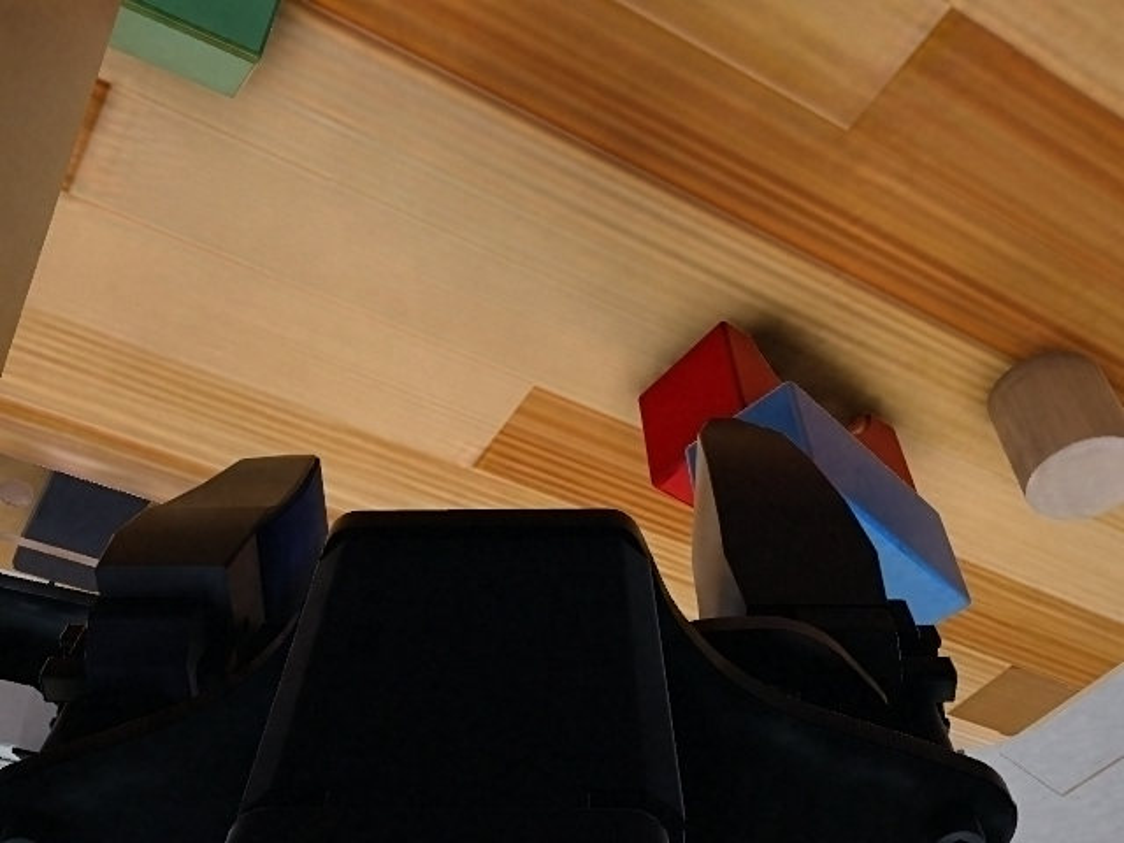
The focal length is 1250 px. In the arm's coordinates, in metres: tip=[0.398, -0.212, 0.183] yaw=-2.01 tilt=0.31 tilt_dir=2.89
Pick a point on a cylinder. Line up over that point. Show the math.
Cylinder: pixel (1075, 445)
Spot straight below the gripper: (496, 150)
Offset right in the image: about 0.125 m
Offset up in the image: about -0.062 m
Image right, in the arm's axes = (cos(yaw), sin(yaw)) = (cos(-2.01), sin(-2.01)) = (-0.425, -0.905)
Image up, in the arm's axes = (-sin(yaw), cos(yaw)) = (0.905, -0.425)
Move = offset right * image right + offset up * image up = 0.125 * (-0.425, -0.905) + (-0.062) * (0.905, -0.425) = (-0.109, -0.087) m
Goal = tip + move = (0.398, -0.212) + (-0.109, -0.087) = (0.289, -0.299) m
Distance to move = sqrt((-0.109)^2 + (-0.087)^2) = 0.139 m
Lined up already (within 0.02 m)? 0.139 >= 0.02, so no
